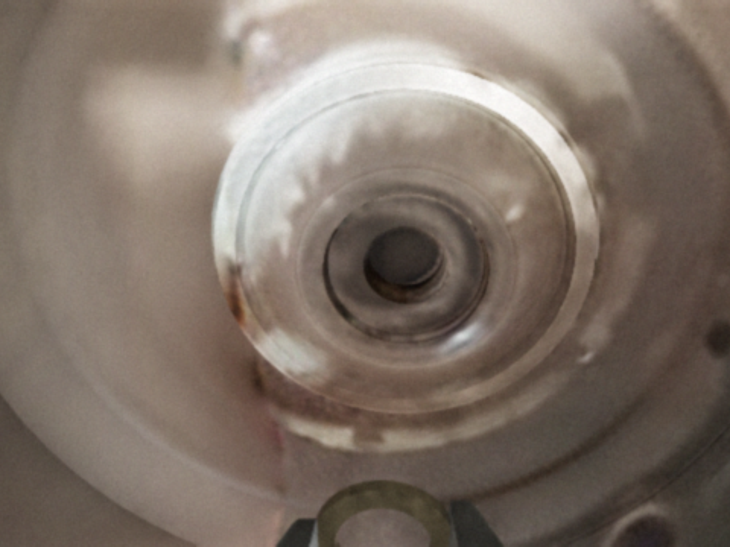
What depth would a depth sensor at the camera report for the spot at column 666, row 509?
Answer: 4.8 in
What depth would a depth sensor at the camera report for the spot at column 69, row 441?
Answer: 5.0 in
What depth would a depth sensor at the camera report for the spot at column 676, row 344?
Answer: 4.8 in
